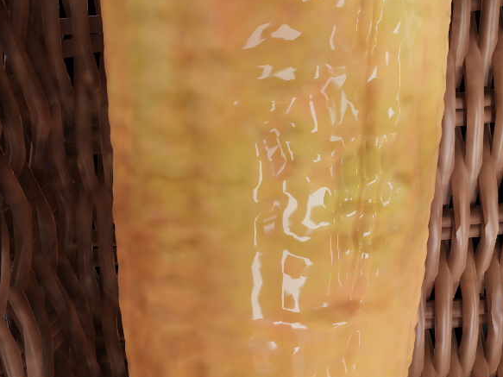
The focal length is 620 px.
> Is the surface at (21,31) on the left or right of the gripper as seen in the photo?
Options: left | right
left
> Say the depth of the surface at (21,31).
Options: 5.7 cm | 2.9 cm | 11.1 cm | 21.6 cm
11.1 cm
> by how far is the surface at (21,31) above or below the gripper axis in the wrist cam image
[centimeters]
1.9 cm up
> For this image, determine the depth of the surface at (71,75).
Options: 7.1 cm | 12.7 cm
12.7 cm
